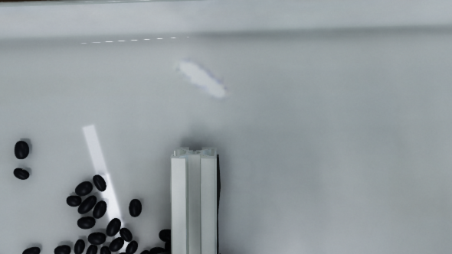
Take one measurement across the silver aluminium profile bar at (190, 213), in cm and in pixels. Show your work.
True size ≈ 2.0 cm
Opposite edges: (171, 213), (218, 213)
Apparent size = 218 - 171 = 47 px
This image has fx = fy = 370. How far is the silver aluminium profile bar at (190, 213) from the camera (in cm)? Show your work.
Depth = focal length × true size / apparent size = 370 × 2.0 / 47 = 15.7 cm
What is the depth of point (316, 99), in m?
0.178
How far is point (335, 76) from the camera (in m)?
0.177
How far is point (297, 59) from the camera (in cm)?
17.6
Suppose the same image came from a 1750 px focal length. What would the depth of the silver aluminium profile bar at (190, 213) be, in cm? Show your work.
Depth = focal length × true size / apparent size = 1750 × 2.0 / 47 = 74.5 cm
